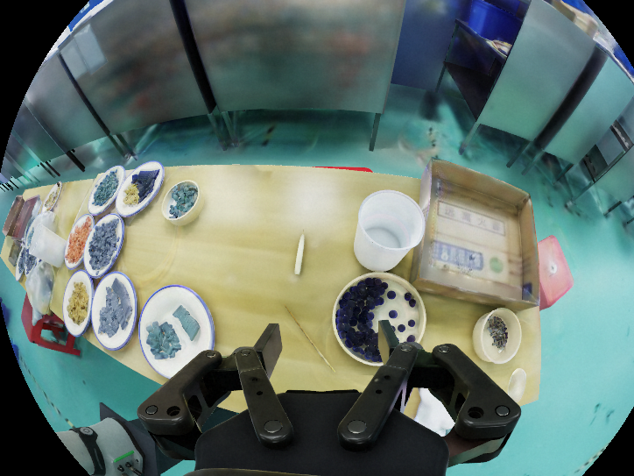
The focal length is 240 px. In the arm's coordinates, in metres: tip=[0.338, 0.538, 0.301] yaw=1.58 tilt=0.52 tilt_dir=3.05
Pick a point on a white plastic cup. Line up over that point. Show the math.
White plastic cup: pixel (390, 229)
Going straight down, the gripper lands at: (330, 335)
Gap right in the picture ≈ 0.140 m
Gap up in the picture ≈ 0.220 m
Picture right, in the arm's axes = (cos(yaw), sin(yaw)) = (cos(1.58), sin(1.58)) = (-0.009, 1.000)
Picture up, in the arm's axes = (-sin(yaw), cos(yaw)) = (-1.000, -0.009)
Move = gap right × picture right + gap up × picture up = 0.140 × (-0.009, 1.000) + 0.220 × (-1.000, -0.009) = (-0.221, 0.138) m
New position = tip + move = (0.338, 0.538) + (-0.221, 0.138) = (0.117, 0.676) m
Distance to move = √((-0.221)² + 0.138²) = 0.261 m
Lined up before the move (within 0.02 m)? 0.261 ≥ 0.02, so no
